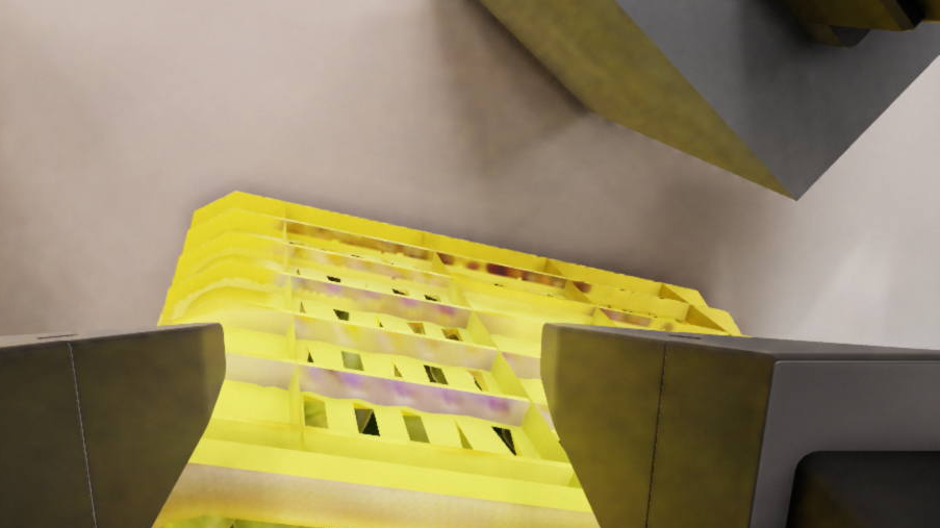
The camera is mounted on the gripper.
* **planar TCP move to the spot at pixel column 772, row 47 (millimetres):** right: 127 / up: 49
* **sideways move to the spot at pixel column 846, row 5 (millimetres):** right: 127
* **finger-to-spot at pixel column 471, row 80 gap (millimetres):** 313
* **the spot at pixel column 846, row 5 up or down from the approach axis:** up
